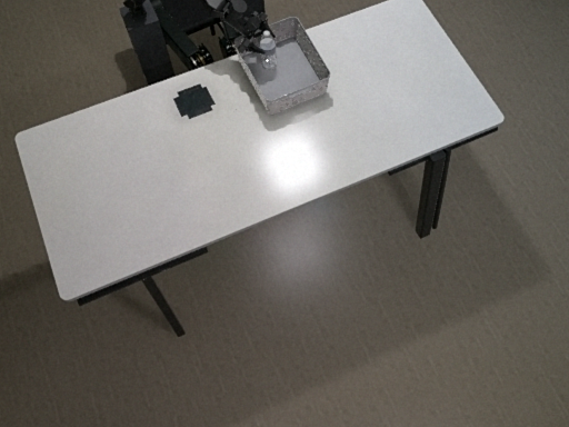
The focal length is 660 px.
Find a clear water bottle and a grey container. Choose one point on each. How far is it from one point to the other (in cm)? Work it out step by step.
Clear water bottle: at (269, 49), depth ≈ 263.9 cm
Grey container: at (302, 78), depth ≈ 274.4 cm
Difference in the image plane ≈ 16.7 cm
Depth difference = 274.4 − 263.9 = 10.5 cm
Distance = √(difference in the image plane² + depth difference²) = √(16.7² + 10.5²) = 19.7 cm
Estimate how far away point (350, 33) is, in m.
2.855
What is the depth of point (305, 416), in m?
2.902
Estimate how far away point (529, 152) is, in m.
3.506
